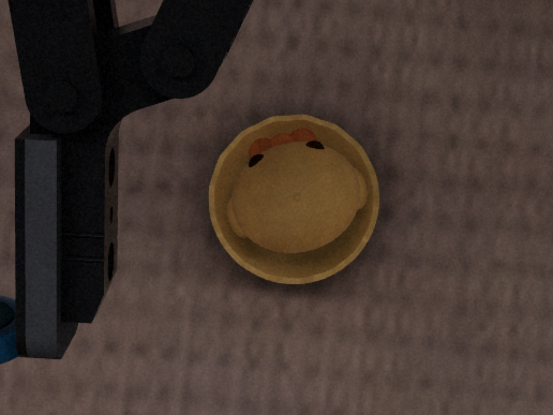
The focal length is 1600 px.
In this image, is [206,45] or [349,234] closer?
[206,45]

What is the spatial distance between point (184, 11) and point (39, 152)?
0.032 metres

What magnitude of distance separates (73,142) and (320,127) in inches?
7.69

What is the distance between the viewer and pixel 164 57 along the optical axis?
0.791 feet

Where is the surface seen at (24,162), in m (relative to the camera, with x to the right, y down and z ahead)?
(-0.039, -0.007, 0.249)

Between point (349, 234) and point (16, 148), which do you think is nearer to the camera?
point (16, 148)

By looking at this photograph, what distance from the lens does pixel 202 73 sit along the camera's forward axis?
0.243 metres

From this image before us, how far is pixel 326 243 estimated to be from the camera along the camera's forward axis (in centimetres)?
43.1

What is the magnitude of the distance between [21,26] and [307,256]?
0.215 m

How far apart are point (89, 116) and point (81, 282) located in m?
0.029

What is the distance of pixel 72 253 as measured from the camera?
25.7cm

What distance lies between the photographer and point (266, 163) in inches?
16.63

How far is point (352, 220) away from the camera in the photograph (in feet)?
1.415

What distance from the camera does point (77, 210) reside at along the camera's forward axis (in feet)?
0.835

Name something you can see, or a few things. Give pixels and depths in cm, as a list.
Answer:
- small yellow toy chick (298, 173): 41.7 cm

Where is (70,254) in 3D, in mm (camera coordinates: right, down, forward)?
(-33, 8, 257)

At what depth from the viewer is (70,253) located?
0.842 feet
